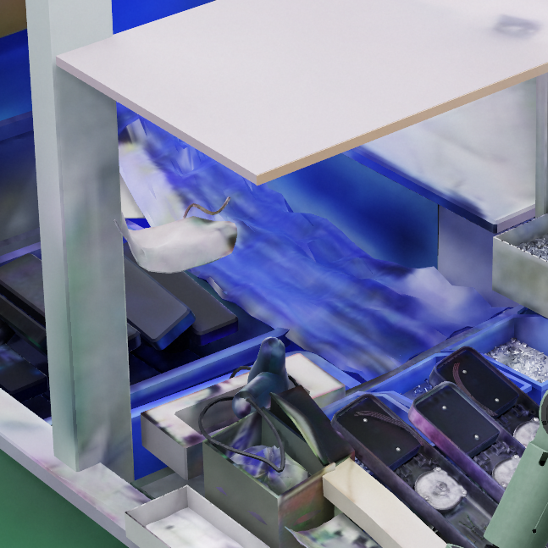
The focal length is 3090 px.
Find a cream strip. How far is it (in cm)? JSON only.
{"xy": [402, 529], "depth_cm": 289.7}
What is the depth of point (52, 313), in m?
3.018
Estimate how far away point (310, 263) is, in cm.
401.3
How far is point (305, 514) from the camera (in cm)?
291.8
